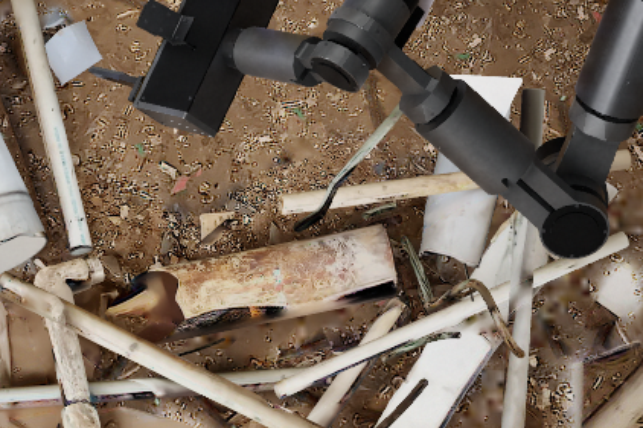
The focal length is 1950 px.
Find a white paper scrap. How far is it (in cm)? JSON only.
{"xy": [67, 54], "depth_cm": 223.8}
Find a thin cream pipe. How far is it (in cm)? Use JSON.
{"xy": [79, 221], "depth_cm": 217.3}
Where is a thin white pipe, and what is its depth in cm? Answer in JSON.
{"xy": [9, 398], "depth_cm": 211.5}
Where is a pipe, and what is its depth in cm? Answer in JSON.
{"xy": [517, 332], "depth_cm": 213.7}
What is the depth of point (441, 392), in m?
2.153
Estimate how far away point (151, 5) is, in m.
1.774
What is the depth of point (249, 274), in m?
2.105
